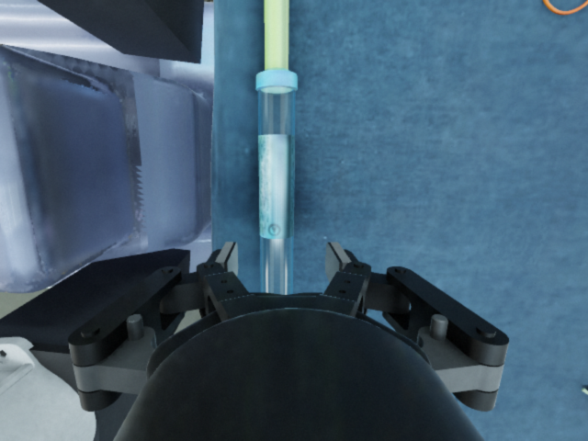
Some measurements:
Is it pixel (x=367, y=90) or pixel (x=51, y=16) that's closer to the camera? Answer in a sentence.

Out of pixel (x=367, y=90) and pixel (x=51, y=16), closest to the camera is pixel (x=367, y=90).

Camera-to-pixel (x=573, y=352) range? Answer in a sentence.

From the viewpoint of this photo, pixel (x=573, y=352) is 30.7 cm away.

what's the real distance pixel (x=474, y=211) to pixel (x=68, y=159)
Answer in a sentence.

Between pixel (x=474, y=211) and pixel (x=68, y=159), the distance is 37.1 cm.

